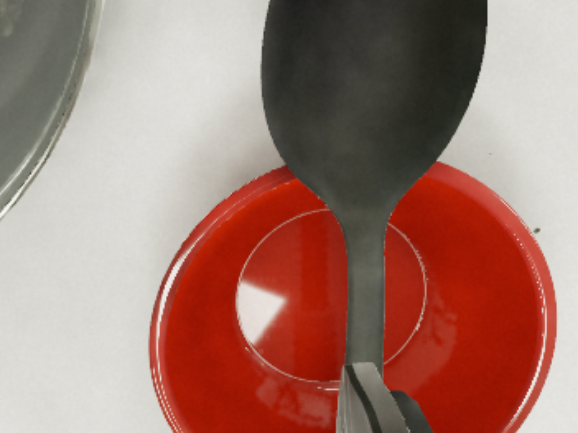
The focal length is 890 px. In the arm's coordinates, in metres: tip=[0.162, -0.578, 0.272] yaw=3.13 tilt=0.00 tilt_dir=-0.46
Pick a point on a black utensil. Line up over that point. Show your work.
Black utensil: at (369, 129)
Spot straight below the gripper: (169, 157)
Offset right in the image: about 0.074 m
Offset up in the image: about 0.024 m
Image right, in the arm's axes = (cos(yaw), sin(yaw)) = (cos(3.13), sin(3.13)) = (-1.000, 0.012)
Image up, in the arm's axes = (-sin(yaw), cos(yaw)) = (-0.012, -1.000)
Move = offset right * image right + offset up * image up = 0.074 * (-1.000, 0.012) + 0.024 * (-0.012, -1.000) = (-0.074, -0.023) m
Goal = tip + move = (0.162, -0.578) + (-0.074, -0.023) = (0.088, -0.601) m
Distance to move = sqrt((-0.074)^2 + (-0.023)^2) = 0.077 m
Already lined up (within 0.02 m)? 0.077 >= 0.02, so no
